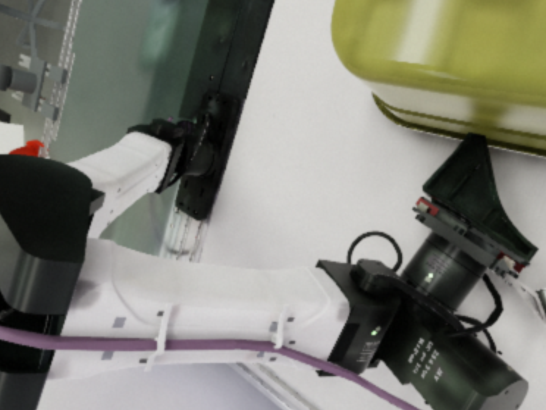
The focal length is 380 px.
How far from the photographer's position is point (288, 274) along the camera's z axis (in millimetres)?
295

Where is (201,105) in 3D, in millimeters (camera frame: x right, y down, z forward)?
(-113, -164, 598)

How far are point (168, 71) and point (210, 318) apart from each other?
1.789 ft

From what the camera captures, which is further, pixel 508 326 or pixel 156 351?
pixel 508 326

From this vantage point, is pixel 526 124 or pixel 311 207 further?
pixel 311 207

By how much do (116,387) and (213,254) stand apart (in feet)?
0.693

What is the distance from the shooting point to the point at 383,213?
44.4cm

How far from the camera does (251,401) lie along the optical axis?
58.0 centimetres

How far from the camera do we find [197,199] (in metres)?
0.609

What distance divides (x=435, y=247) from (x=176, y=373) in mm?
437

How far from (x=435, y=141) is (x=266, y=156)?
23.5 centimetres

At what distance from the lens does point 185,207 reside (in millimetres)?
626

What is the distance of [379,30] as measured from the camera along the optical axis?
0.256 metres

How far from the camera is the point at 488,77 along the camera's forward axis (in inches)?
8.59

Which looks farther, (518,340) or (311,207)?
(311,207)

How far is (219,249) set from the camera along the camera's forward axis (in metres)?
0.602

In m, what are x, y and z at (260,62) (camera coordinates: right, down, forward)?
(-0.018, -0.216, 0.546)

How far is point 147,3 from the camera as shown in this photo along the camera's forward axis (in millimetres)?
692

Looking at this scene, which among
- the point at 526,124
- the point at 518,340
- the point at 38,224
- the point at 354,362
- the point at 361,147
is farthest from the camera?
the point at 361,147

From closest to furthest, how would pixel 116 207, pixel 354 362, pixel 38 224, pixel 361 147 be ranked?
pixel 38 224 → pixel 354 362 → pixel 116 207 → pixel 361 147

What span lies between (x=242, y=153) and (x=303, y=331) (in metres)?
0.352

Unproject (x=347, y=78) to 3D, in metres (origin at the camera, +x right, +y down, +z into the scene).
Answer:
(0.096, -0.164, 0.465)

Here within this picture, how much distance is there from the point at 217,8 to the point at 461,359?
0.574m
